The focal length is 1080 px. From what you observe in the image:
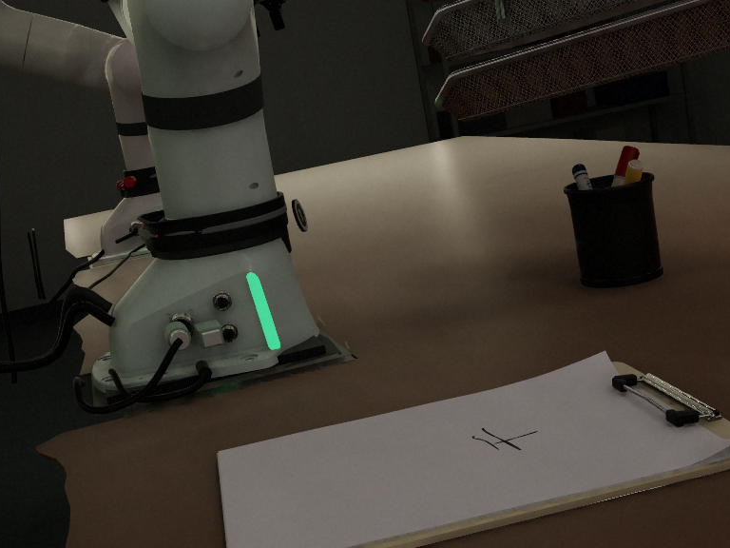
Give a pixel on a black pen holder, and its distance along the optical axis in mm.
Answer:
[624, 239], 1068 mm

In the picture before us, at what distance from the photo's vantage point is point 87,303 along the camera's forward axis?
995 millimetres

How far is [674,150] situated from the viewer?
2.032 metres

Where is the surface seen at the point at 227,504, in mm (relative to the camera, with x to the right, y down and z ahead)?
(-87, 146, 682)

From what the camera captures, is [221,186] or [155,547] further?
[221,186]

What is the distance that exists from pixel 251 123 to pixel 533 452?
450 millimetres

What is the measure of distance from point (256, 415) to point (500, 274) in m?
0.451

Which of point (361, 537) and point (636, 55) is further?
point (636, 55)

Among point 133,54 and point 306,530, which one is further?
point 133,54

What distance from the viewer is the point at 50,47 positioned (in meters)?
1.896

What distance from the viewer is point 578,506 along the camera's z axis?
602mm

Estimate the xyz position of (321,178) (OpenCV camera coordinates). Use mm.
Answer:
(-112, -246, 2780)

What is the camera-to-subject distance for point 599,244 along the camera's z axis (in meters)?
1.076

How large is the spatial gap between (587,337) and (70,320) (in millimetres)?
473

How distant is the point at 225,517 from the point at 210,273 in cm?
36.2

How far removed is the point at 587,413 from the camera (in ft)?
2.388

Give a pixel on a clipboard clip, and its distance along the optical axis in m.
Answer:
[694, 415], 0.674 m

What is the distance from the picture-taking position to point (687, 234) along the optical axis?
1.269 m

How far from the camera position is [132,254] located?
1.960 metres
